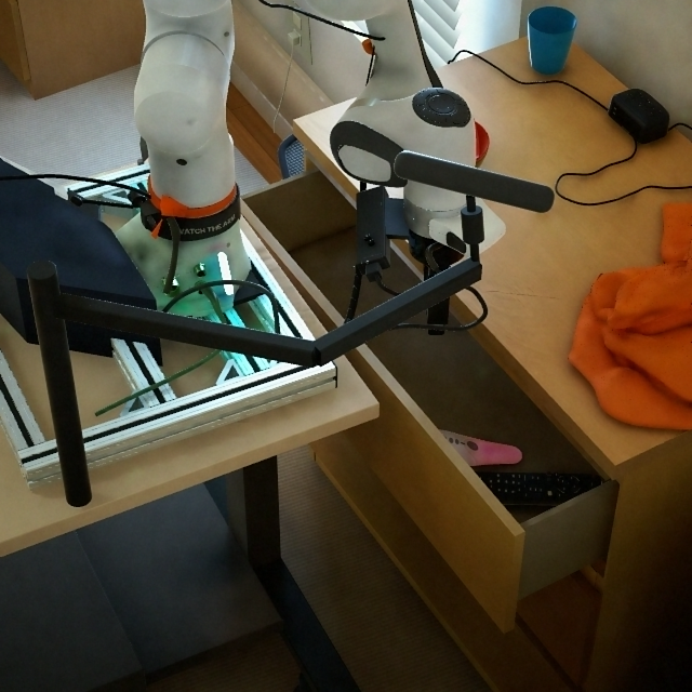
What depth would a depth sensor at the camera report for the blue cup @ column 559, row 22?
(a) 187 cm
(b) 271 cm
b
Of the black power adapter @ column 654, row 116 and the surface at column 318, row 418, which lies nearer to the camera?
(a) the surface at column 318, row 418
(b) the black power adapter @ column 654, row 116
a
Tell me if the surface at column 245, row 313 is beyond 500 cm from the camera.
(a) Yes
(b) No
b
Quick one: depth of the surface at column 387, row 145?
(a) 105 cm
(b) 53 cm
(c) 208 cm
c
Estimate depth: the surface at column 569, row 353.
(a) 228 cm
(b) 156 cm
a
